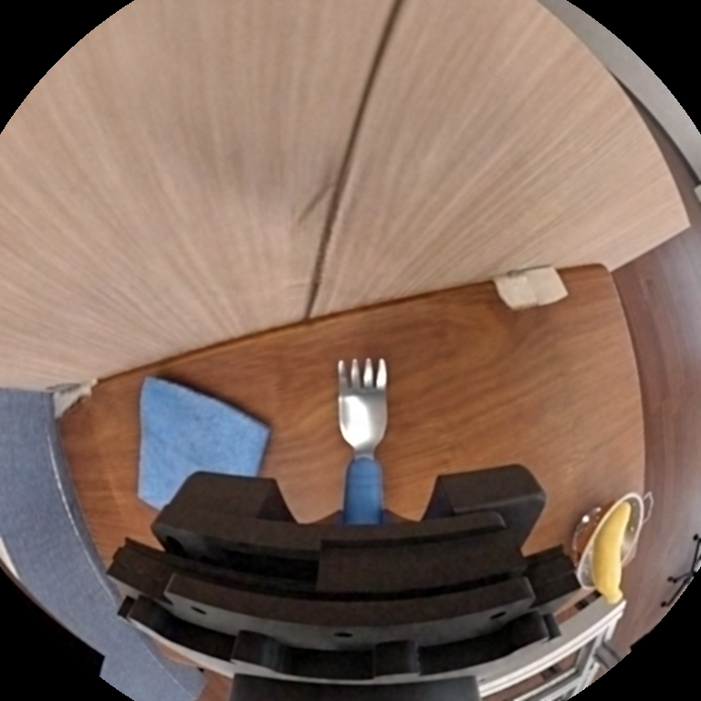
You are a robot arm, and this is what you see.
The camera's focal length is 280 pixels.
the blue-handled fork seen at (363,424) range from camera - 146 millimetres
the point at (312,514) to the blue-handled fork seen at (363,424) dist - 94 millimetres
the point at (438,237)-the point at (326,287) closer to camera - the point at (438,237)
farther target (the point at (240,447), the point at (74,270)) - the point at (240,447)
